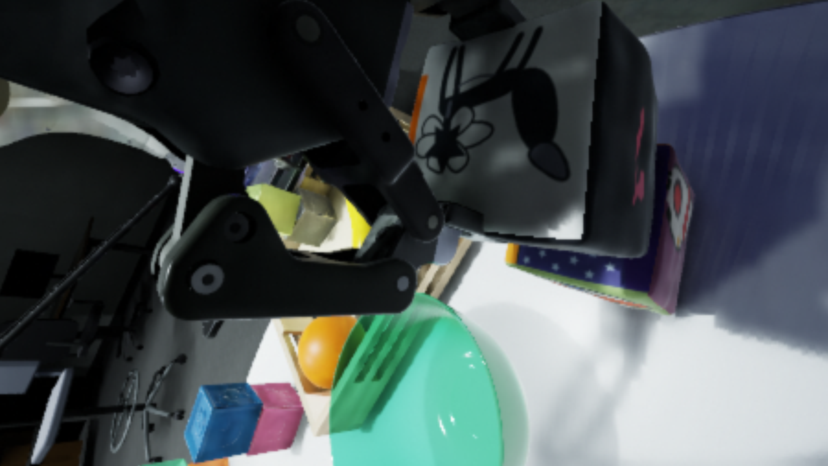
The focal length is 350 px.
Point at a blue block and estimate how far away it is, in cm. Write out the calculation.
Position in the image: (218, 426)
Endpoints: (191, 414), (253, 433)
Span in pixels = √((253 − 191)² + (433 − 414)²) = 65 px
True span ≈ 7.4 cm
Distance = focal length × true span ÷ span in pixels = 350 × 7.4 ÷ 65 = 39.8 cm
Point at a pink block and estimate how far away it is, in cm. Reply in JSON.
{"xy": [275, 420], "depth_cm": 40.9}
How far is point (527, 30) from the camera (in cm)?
12.1
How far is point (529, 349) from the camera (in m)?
0.265
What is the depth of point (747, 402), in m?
0.181
